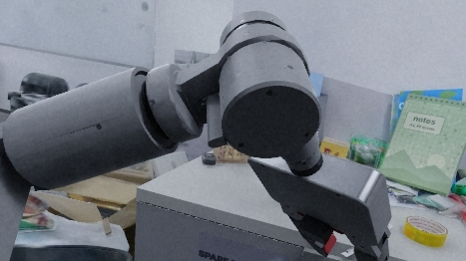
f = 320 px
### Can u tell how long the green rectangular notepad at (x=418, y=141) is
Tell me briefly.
Best guess, 29.8 cm.

